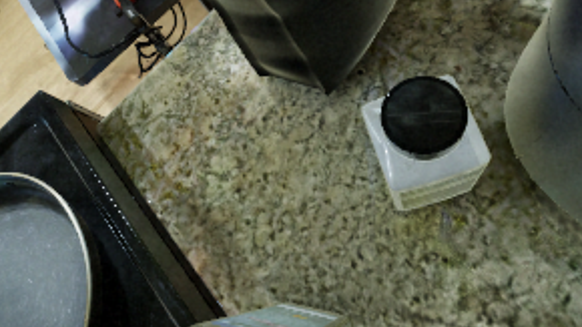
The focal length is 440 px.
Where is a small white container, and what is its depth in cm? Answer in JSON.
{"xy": [418, 167], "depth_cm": 31.5}
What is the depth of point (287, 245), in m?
0.460
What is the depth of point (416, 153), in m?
0.285
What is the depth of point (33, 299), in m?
0.462
